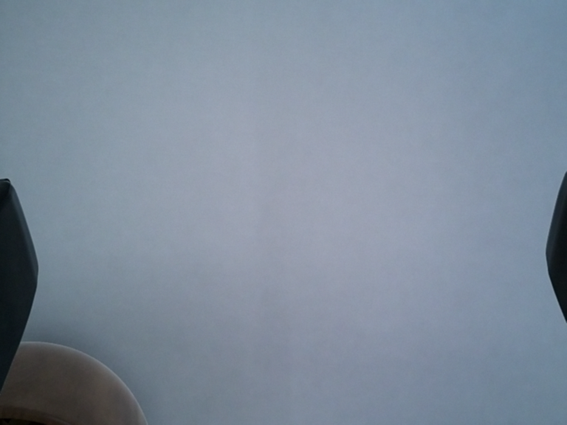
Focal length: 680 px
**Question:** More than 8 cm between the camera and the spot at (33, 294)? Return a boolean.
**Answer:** true

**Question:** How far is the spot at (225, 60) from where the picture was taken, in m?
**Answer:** 0.243 m

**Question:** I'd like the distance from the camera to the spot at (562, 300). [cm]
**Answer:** 12.5 cm

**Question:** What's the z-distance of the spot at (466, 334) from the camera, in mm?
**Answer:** 267 mm

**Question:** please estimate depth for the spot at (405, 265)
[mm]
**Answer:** 260 mm

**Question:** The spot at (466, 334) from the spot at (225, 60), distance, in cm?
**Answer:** 14.1 cm

